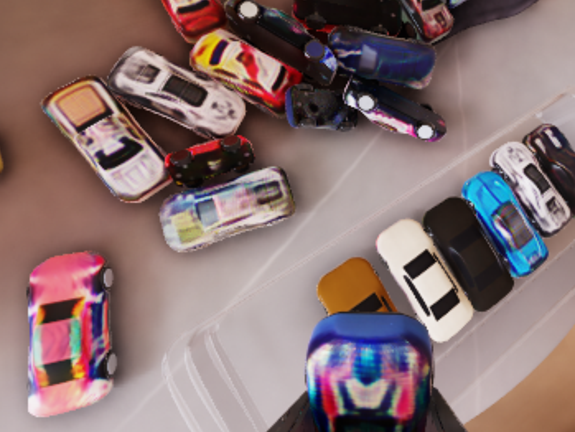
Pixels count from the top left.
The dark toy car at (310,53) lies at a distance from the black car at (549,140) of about 16.8 cm.
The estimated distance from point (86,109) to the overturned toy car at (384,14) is 16.9 cm.
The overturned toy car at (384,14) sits 20.7 cm from the camera.
